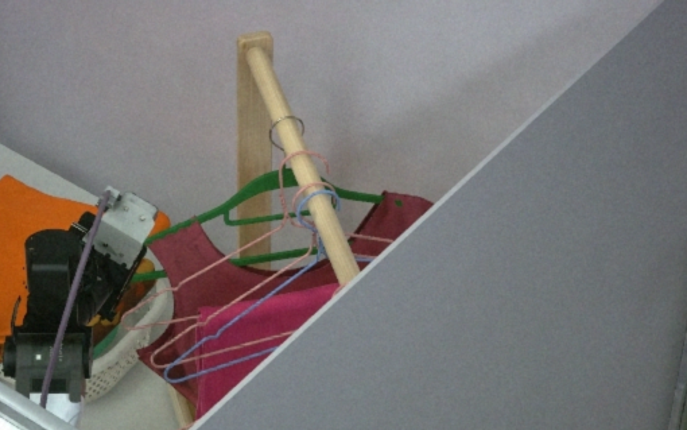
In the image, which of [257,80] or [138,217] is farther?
[257,80]

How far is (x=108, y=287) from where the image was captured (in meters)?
2.31

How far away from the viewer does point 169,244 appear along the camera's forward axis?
8.434ft

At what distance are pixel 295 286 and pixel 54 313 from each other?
51.4 centimetres

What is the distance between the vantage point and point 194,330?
2.67 metres

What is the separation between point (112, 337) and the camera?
3023 millimetres

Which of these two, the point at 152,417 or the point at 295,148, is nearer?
the point at 295,148

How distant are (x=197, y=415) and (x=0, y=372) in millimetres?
394

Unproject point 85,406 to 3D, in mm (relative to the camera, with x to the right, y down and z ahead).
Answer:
(-347, 257, 2940)

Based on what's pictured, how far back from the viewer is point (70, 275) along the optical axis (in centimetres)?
221.3

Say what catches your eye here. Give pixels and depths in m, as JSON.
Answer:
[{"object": "green hanger", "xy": [252, 186], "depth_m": 2.551}, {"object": "wooden clothes rack", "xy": [262, 101], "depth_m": 2.661}]

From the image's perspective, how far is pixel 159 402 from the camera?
2.95 m

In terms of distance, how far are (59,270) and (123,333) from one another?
858 millimetres

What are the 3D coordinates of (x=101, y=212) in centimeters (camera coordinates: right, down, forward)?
(-23.8, -0.3, 214.9)

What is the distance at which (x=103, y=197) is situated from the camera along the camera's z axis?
226.0 centimetres

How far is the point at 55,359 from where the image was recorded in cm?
211.7

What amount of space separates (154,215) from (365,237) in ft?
1.19

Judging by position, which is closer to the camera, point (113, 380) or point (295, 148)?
point (295, 148)
